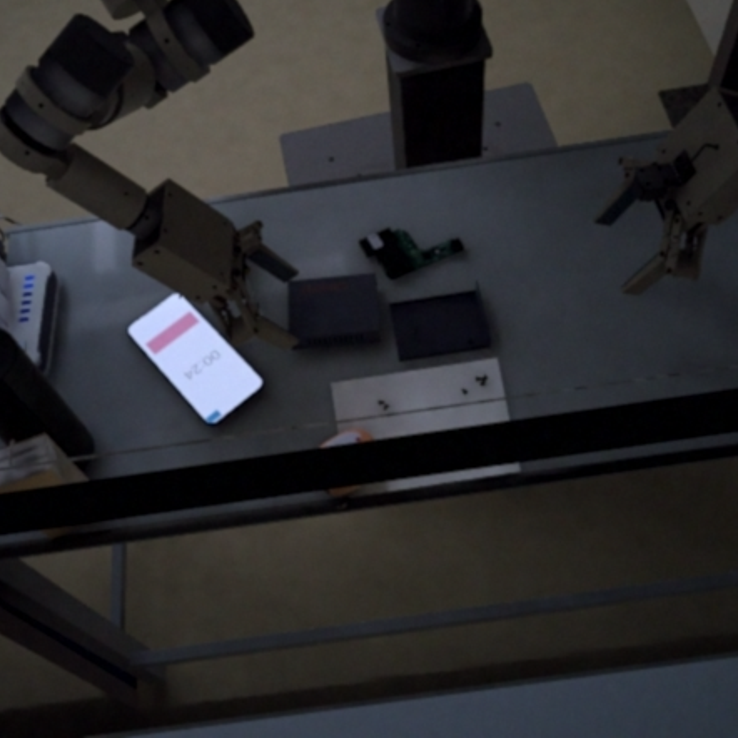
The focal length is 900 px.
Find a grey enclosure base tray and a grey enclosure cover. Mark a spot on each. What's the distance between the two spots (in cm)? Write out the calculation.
Grey enclosure base tray: pixel (411, 318), depth ~ 95.3 cm
Grey enclosure cover: pixel (321, 321), depth ~ 93.5 cm
Gap across the image ~ 9.6 cm
Depth gap = 95.3 - 93.5 = 1.8 cm
Straight-line distance = sqrt(gap across the image**2 + depth gap**2) = sqrt(9.6**2 + 1.8**2) = 9.8 cm
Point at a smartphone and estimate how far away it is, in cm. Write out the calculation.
Location: (206, 373)
Edge pixels: (168, 381), (221, 335)
Size in the image = sqrt((221 - 168)**2 + (381 - 335)**2) = 70 px
True size ~ 7.4 cm
Distance = focal length * true size / size in the image = 900 * 7.4 / 70 = 95.1 cm
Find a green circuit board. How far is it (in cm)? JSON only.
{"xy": [399, 257], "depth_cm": 98.7}
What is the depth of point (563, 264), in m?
0.970
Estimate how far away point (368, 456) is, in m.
0.681
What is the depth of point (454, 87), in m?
1.247
